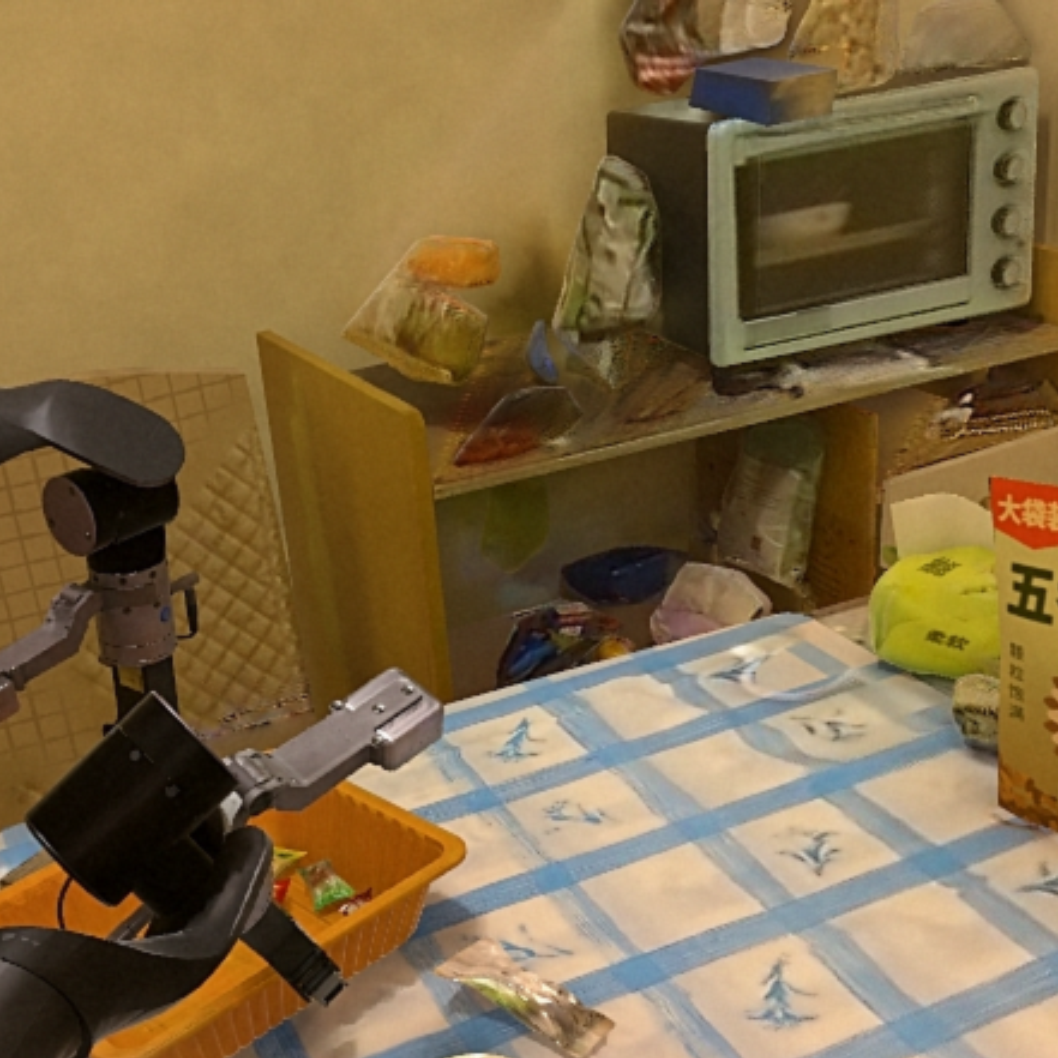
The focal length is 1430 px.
Prompt: Please report the distance between the lens and the translucent snack wrapper. Report lengths in meters. Return JSON.
Response: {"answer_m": 0.83}

Prompt: Before I go further, how long is the white green plastic bag at pixel (605, 289)? Report lengths in meters. Return JSON.
Response: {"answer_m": 0.25}

Prompt: Say the depth of the orange package at pixel (461, 272). Report lengths in meters. Return JSON.
Response: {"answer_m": 1.78}

